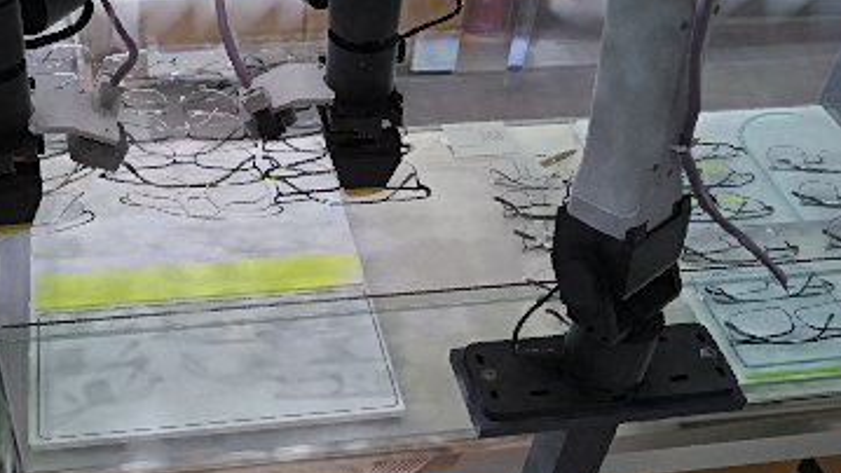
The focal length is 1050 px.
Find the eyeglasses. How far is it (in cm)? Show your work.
Pixel: (244, 193)
Edges: (208, 194), (271, 194)
Apparent size = 271 - 208 = 63 px
True size ~ 5.7 cm
Distance = focal length * true size / apparent size = 1050 * 5.7 / 63 = 95.0 cm
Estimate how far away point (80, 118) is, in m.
0.82
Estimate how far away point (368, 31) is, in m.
0.80
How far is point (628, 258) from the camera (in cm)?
68.5
